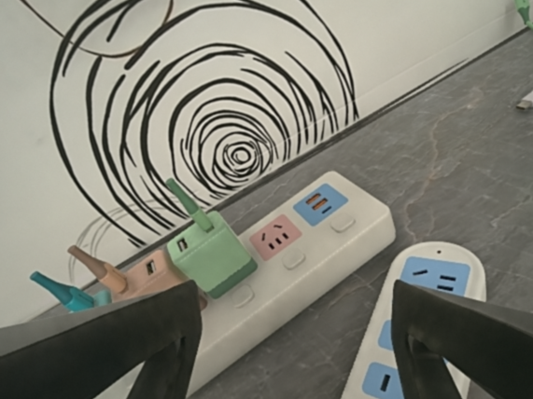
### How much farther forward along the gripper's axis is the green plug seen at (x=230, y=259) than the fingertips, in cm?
13 cm.

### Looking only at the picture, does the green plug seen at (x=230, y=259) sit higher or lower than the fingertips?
Higher.

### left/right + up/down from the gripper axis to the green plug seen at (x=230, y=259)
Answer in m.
Left 0.04 m and down 0.04 m.

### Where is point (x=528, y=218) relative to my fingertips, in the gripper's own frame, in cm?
Right 15 cm, down 2 cm and forward 13 cm.

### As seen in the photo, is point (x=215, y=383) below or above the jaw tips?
Below.

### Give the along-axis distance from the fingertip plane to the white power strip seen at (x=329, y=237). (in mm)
141 mm.

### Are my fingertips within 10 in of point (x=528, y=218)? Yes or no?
Yes.

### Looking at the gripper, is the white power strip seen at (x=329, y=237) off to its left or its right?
Right.

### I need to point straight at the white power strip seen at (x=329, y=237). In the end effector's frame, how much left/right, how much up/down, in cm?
Right 2 cm and down 3 cm.

